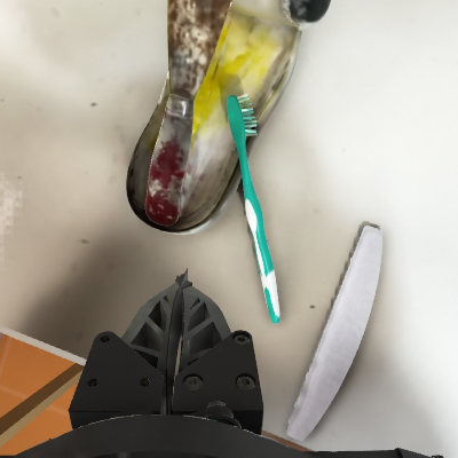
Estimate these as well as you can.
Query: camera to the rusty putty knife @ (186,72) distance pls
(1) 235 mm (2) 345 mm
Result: (1) 235 mm
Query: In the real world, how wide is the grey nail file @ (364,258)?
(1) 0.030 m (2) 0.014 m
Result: (1) 0.030 m
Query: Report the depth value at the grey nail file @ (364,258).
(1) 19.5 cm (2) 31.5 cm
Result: (2) 31.5 cm
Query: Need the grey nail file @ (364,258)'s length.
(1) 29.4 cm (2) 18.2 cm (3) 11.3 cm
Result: (2) 18.2 cm
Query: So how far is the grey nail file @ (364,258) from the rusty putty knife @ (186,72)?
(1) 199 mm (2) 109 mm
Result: (1) 199 mm
